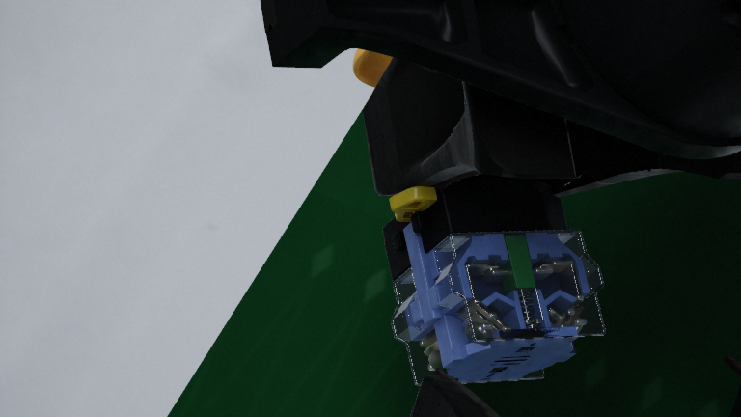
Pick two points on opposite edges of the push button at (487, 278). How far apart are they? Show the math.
Actual span ≈ 4.2 cm
Edge pixels: (393, 287), (600, 268)
Span in pixels = √((600 - 393)² + (287 - 268)²) = 208 px
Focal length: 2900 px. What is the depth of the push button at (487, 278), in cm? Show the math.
Depth = focal length × actual span / span in pixels = 2900 × 4.2 / 208 = 58.6 cm
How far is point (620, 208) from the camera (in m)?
0.712
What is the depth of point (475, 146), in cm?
52.9
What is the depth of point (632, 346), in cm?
68.8
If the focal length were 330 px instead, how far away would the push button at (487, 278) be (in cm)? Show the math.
Depth = focal length × actual span / span in pixels = 330 × 4.2 / 208 = 6.7 cm
